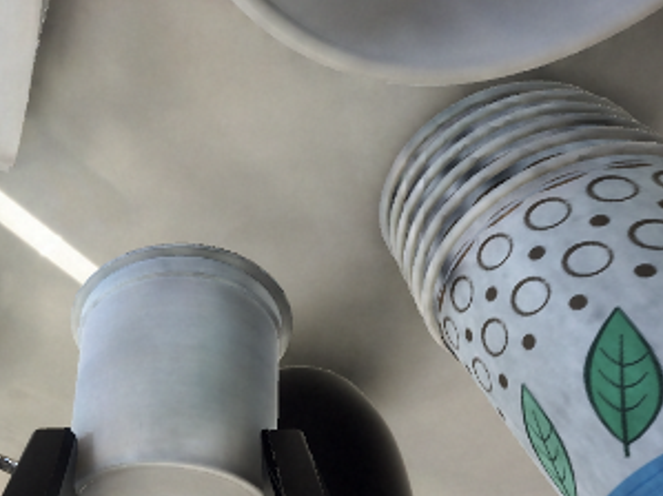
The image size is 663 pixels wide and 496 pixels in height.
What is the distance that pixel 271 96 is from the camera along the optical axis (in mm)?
204

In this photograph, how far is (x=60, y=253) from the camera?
22.0 cm

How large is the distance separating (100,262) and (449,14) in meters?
0.175

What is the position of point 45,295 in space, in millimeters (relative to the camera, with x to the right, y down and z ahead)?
(-125, 21, 231)

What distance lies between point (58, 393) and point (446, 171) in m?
0.208

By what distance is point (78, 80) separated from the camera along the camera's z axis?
18.4 centimetres

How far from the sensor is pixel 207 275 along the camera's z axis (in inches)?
4.45

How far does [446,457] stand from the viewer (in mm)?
354

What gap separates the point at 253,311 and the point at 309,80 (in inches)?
4.43

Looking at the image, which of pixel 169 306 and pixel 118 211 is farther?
pixel 118 211

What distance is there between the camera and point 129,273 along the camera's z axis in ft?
0.367

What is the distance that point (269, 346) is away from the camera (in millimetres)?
116

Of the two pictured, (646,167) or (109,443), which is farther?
(646,167)

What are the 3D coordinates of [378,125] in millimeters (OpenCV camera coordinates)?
(14, -44, 220)

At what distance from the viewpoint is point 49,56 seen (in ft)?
0.581

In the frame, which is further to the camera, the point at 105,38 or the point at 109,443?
the point at 105,38

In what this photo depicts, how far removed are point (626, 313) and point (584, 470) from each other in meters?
0.036

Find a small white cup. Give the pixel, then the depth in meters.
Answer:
(220, 342), 0.104 meters
